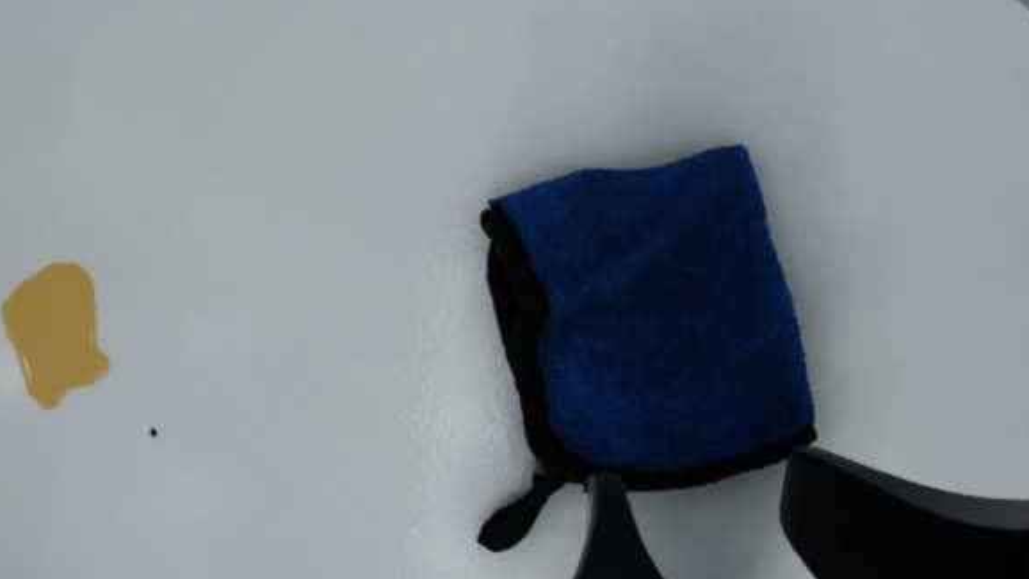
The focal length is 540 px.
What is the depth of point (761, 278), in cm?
17.4
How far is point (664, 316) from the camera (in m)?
0.175
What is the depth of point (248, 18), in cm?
17.9
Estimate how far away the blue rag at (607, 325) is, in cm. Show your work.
Actual size ≈ 11.2 cm
Edge pixels: (564, 176), (656, 491)
Apparent size = √((656 - 564)² + (491 - 176)²) = 328 px
Depth = focal length · actual size / apparent size = 540 · 11.2 / 328 = 18.4 cm
